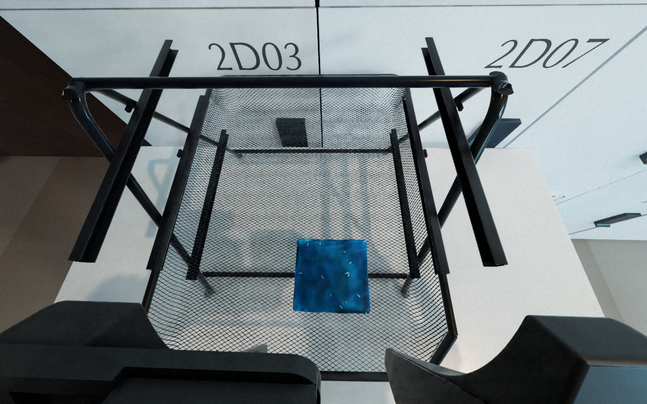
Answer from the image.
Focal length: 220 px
Which one is closer up, the black mesh rack at (x=153, y=90) or the blue cube at (x=328, y=269)?
Answer: The blue cube.
Depth comparison between the surface at (x=211, y=33) and the surface at (x=502, y=189): which is farther?
Answer: The surface at (x=502, y=189).
is the surface at (x=155, y=199) closer than 180 millimeters to the camera
(Y/N)
Answer: N.
Is it the case that the surface at (x=157, y=254) is closer to the camera than the surface at (x=553, y=361)? (Y/N)
Answer: N.
Depth reading at the surface at (x=216, y=84)?
Answer: Approx. 149 millimeters.
What's the camera's distance to the surface at (x=578, y=267)?
Answer: Approx. 331 millimeters.
dist the black mesh rack at (x=153, y=90) to the blue cube at (x=328, y=269)?
Answer: Approx. 235 millimeters.
